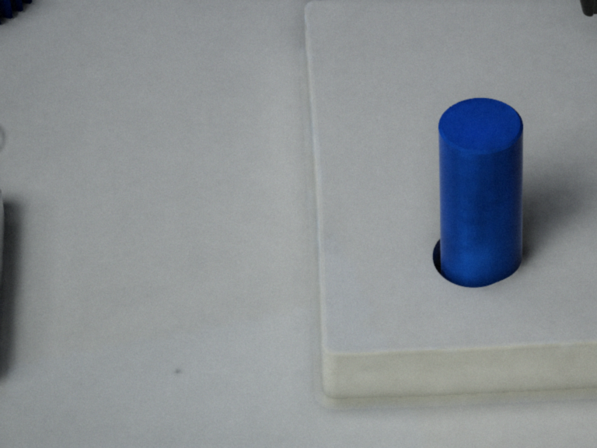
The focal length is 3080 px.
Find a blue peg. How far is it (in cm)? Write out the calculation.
Location: (472, 255)
Opposite edges: (439, 192), (522, 192)
Size in the image = 522 − 439 = 83 px
Physical size ≈ 1.6 cm
Distance from the camera = focal length × physical size ÷ size in the image = 3080 × 1.6 ÷ 83 = 59.4 cm
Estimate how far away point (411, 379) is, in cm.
59.1
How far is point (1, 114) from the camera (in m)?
0.66
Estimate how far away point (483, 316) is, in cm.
59.2
